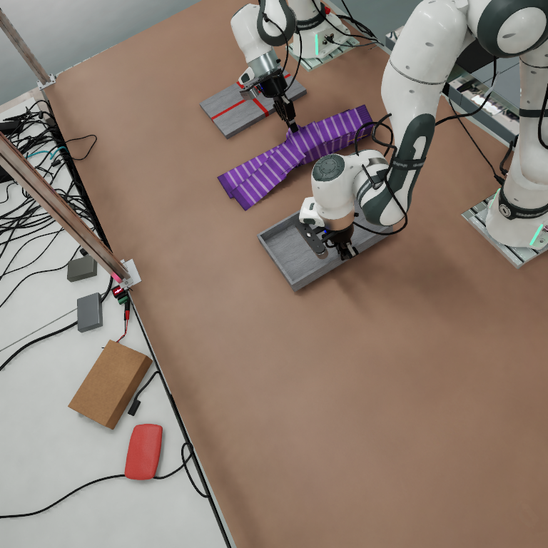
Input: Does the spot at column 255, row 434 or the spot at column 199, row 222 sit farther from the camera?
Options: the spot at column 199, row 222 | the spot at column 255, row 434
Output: the spot at column 199, row 222
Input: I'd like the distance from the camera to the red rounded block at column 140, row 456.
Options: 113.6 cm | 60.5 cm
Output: 113.6 cm
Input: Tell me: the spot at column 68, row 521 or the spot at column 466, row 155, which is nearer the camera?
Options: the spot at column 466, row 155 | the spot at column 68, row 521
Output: the spot at column 68, row 521
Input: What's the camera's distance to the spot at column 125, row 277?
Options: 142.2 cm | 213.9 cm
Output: 142.2 cm
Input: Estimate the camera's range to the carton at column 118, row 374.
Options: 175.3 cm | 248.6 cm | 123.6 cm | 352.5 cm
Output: 123.6 cm
